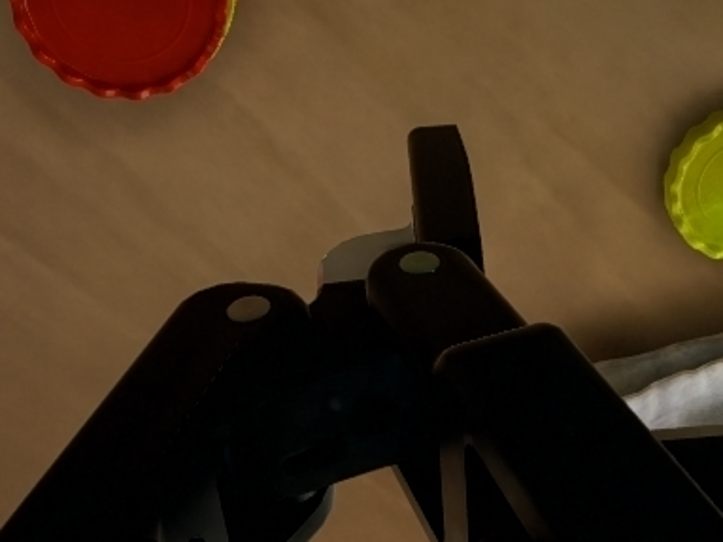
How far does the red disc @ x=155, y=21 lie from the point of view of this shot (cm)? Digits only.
18
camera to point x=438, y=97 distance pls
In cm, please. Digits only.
22
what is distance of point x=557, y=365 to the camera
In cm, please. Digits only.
10
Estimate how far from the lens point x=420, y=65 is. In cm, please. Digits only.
22
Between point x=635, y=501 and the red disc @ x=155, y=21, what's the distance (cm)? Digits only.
12
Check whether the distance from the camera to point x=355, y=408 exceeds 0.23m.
no
